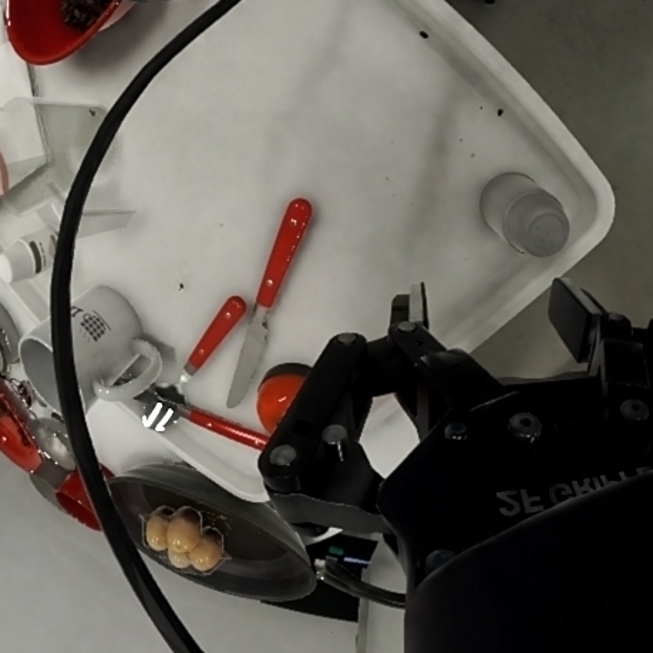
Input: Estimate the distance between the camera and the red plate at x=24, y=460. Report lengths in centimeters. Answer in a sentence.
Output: The depth is 57.0 cm.
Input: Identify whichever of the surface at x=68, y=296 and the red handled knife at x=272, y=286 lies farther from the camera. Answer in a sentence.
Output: The red handled knife at x=272, y=286 is the farther one.
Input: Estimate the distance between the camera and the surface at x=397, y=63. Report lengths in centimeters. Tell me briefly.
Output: Roughly 19.6 cm from the viewpoint.
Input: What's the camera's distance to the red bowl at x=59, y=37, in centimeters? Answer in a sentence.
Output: I'd estimate 19.5 cm.
